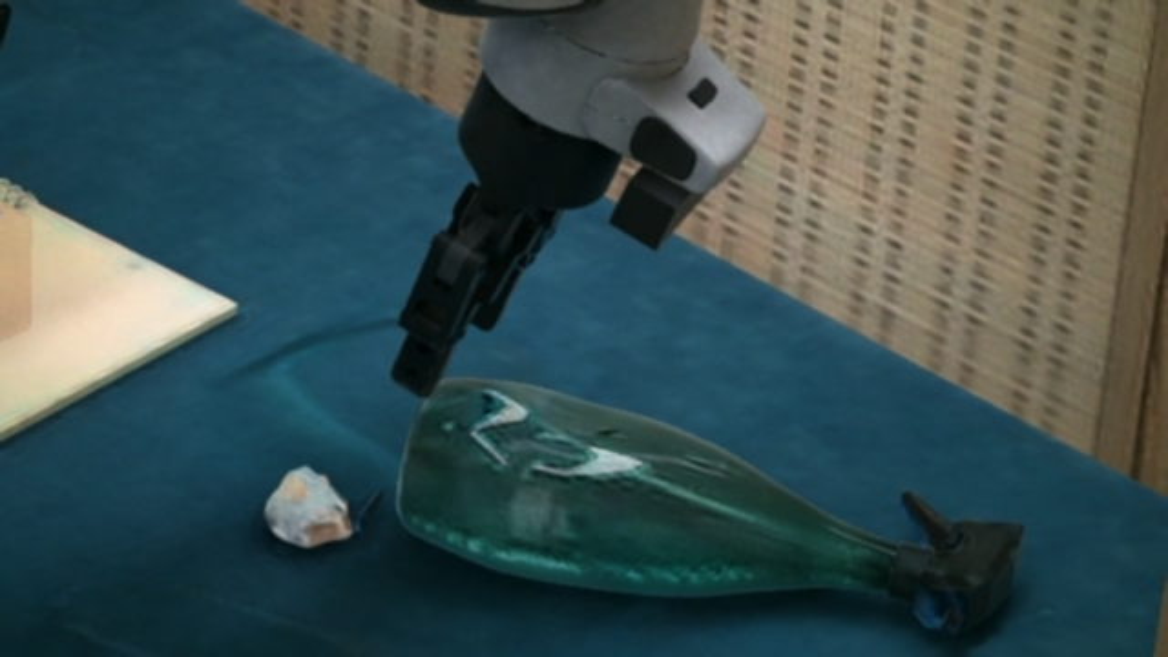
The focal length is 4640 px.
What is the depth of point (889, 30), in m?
2.744
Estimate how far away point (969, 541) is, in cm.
223.3
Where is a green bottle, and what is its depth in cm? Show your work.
Position in the image: (575, 504)
Endpoints: (405, 450), (892, 572)
Size in the image = √((892 - 405)² + (572 - 450)²) = 502 px
Physical size ≈ 23.9 cm
Distance = focal length × physical size / size in the image = 4640 × 23.9 / 502 = 220.9 cm
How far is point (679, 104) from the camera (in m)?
2.064
